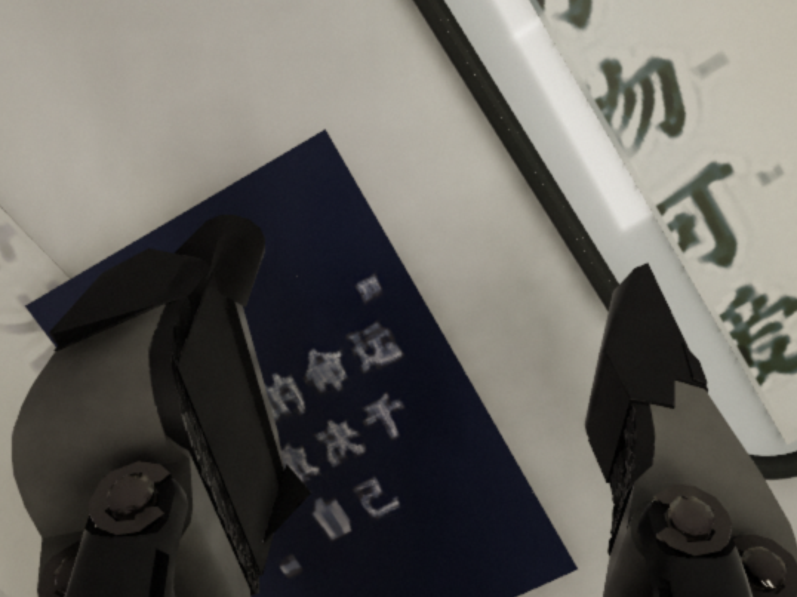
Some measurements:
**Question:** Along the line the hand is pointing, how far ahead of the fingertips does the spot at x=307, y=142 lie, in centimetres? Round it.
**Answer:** about 6 centimetres

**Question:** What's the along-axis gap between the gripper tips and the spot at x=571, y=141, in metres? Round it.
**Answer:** about 0.06 metres

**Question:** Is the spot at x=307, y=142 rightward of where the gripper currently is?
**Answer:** no

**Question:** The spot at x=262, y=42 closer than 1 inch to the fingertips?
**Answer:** no

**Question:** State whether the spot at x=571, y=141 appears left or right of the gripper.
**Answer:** right

